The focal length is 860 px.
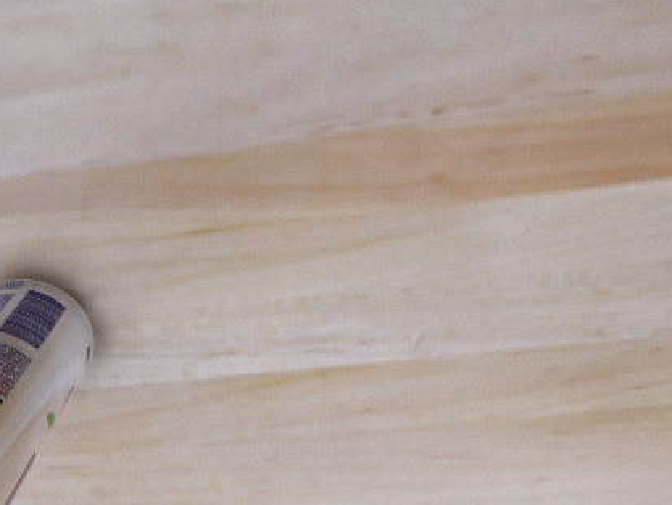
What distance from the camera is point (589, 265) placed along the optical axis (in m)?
0.34

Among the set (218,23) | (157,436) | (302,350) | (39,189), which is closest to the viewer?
(218,23)

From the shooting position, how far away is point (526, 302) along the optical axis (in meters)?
0.35

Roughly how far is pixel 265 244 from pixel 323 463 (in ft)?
0.36

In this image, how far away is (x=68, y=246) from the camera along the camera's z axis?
13.63 inches

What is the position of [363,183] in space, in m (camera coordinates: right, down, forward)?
(0.010, -0.027, 0.328)

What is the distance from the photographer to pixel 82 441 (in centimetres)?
38.9

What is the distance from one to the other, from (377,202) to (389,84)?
0.05 m

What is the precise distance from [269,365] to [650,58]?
19.1 cm

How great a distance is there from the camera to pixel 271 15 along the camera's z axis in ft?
0.99

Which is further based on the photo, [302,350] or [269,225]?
[302,350]

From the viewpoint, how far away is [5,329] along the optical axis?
0.31m

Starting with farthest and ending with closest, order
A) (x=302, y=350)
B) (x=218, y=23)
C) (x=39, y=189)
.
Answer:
(x=302, y=350), (x=39, y=189), (x=218, y=23)

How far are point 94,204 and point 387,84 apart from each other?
12.5cm

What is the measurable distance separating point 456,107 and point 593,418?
0.490 feet

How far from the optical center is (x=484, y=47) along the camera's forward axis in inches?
11.97

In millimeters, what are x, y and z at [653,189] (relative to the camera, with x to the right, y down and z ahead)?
(118, -24, 324)

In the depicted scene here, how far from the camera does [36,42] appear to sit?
0.31 meters

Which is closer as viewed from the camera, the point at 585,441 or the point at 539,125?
the point at 539,125

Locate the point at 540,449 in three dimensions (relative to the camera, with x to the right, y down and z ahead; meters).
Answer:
(0.088, 0.084, 0.378)

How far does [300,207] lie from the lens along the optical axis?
334 mm

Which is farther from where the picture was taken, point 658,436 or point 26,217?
point 658,436

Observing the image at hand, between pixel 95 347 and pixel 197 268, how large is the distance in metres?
0.06
